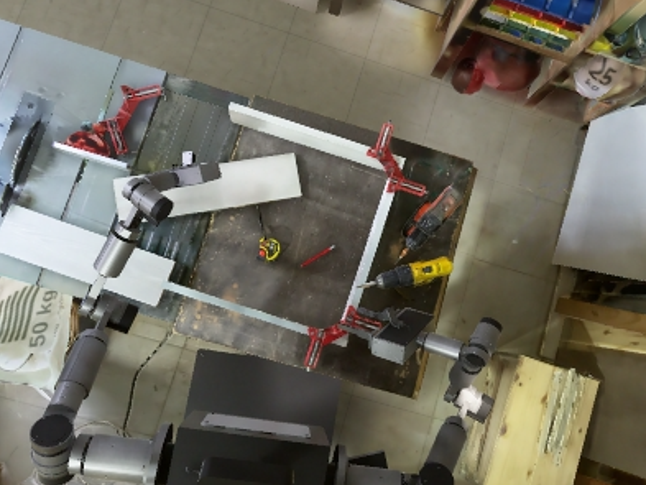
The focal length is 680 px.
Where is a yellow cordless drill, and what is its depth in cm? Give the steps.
Location: (423, 277)
Opposite edges: (357, 287), (451, 265)
Apparent span = sqrt((451 - 357)^2 + (287 - 265)^2) = 97 px
Actual span: about 24.1 cm
Depth = focal length * actual span / apparent span = 680 * 24.1 / 97 = 168.9 cm
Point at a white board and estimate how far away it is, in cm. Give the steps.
Location: (50, 232)
Opposite edges: (42, 266), (58, 220)
Apparent span = sqrt((58 - 42)^2 + (266 - 220)^2) = 49 px
Actual span: about 12.2 cm
Depth = focal length * actual span / apparent span = 680 * 12.2 / 49 = 169.3 cm
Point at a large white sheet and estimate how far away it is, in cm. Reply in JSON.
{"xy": [645, 222], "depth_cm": 240.9}
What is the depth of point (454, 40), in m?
2.527
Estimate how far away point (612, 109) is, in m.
2.726
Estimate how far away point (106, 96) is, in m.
1.810
